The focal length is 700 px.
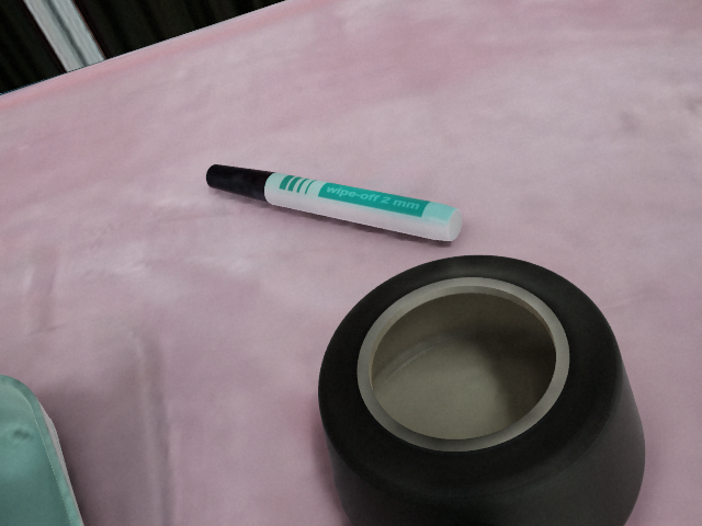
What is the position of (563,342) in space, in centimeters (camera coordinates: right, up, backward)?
(5.8, -2.2, -19.0)

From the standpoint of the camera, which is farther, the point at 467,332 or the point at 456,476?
the point at 467,332

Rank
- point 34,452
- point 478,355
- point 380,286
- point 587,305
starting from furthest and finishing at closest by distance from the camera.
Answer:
point 34,452 > point 478,355 > point 380,286 > point 587,305

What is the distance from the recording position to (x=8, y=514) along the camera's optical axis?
265 millimetres

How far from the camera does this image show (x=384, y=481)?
0.18m

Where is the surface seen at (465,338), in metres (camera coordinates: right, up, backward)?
(0.043, -0.028, -0.260)

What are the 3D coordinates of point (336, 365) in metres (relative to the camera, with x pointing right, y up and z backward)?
(-0.004, -0.030, -0.206)

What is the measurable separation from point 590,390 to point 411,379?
87 mm

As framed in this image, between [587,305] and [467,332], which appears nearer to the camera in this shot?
[587,305]

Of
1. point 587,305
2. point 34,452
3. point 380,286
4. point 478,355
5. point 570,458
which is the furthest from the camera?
point 34,452

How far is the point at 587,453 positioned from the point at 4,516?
21.8 cm

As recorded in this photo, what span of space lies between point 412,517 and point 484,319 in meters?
0.09

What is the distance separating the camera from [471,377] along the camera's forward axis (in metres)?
0.25

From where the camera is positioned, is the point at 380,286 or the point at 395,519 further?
the point at 380,286

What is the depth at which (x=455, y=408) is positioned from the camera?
244 millimetres

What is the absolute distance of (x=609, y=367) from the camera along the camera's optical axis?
183 millimetres

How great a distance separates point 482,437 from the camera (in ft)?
0.58

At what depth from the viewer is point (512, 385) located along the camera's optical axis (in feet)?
0.80

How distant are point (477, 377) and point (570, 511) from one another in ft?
0.25

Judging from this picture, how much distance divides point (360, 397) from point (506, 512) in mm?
49

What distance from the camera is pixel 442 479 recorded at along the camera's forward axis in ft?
0.57

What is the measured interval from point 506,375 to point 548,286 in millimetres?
53

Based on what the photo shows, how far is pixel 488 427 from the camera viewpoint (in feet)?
0.78
